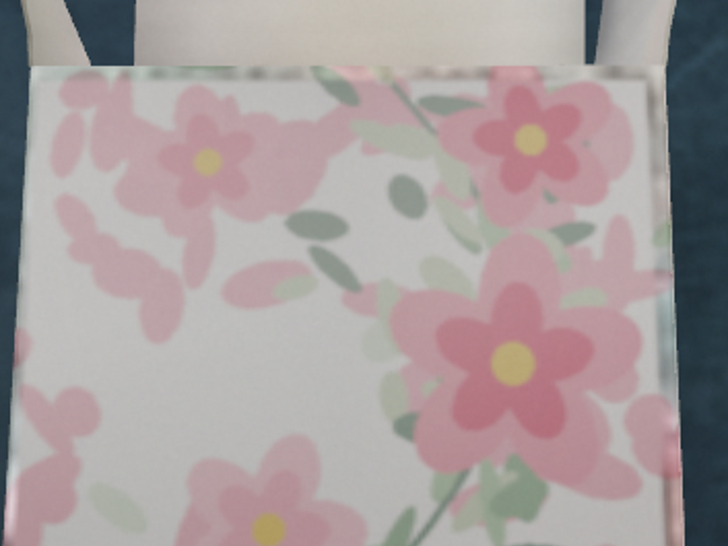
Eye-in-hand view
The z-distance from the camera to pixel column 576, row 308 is 9.8 centimetres.
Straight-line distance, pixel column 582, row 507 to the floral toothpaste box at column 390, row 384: 1.9 centimetres.
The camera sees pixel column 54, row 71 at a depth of 10.2 centimetres.
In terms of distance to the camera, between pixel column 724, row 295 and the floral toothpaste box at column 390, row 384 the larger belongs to pixel column 724, row 295.
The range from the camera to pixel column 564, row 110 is 10.1 centimetres.
